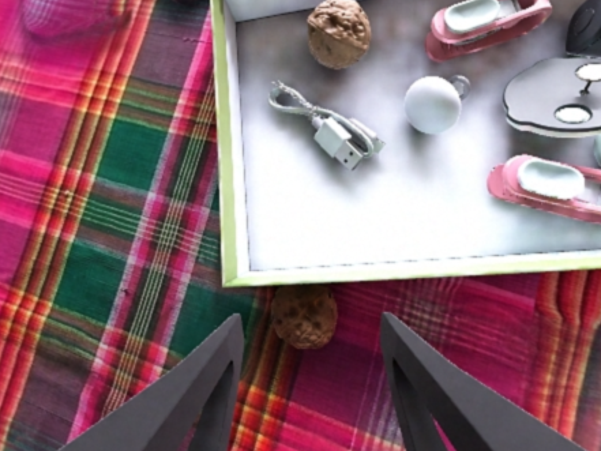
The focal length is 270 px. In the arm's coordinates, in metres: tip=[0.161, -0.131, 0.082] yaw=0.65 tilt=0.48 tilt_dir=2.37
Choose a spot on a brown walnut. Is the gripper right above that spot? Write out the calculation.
Brown walnut: at (301, 308)
Where the gripper would land: (313, 312)
Gap right in the picture ≈ -0.005 m
Gap up in the picture ≈ 0.001 m
Picture right, in the arm's axes = (cos(yaw), sin(yaw)) = (cos(0.65), sin(0.65)) = (0.796, 0.605)
Picture up, in the arm's axes = (-sin(yaw), cos(yaw)) = (-0.605, 0.796)
Move = gap right * picture right + gap up * picture up = -0.005 * (0.796, 0.605) + 0.001 * (-0.605, 0.796) = (-0.005, -0.002) m
Goal = tip + move = (0.161, -0.131) + (-0.005, -0.002) = (0.156, -0.133) m
Distance to move = sqrt((-0.005)^2 + (-0.002)^2) = 0.005 m
Lined up (within 0.02 m)? 0.005 < 0.02, so yes
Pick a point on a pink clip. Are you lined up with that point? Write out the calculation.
Pink clip: at (461, 38)
Where the gripper would land: (313, 312)
Gap right in the picture ≈ 0.073 m
Gap up in the picture ≈ 0.123 m
Picture right, in the arm's axes = (cos(yaw), sin(yaw)) = (cos(0.65), sin(0.65)) = (0.796, 0.605)
Picture up, in the arm's axes = (-sin(yaw), cos(yaw)) = (-0.605, 0.796)
Move = gap right * picture right + gap up * picture up = 0.073 * (0.796, 0.605) + 0.123 * (-0.605, 0.796) = (-0.016, 0.142) m
Goal = tip + move = (0.161, -0.131) + (-0.016, 0.142) = (0.145, 0.011) m
Distance to move = sqrt((-0.016)^2 + 0.142^2) = 0.143 m
Lined up (within 0.02 m)? 0.143 >= 0.02, so no
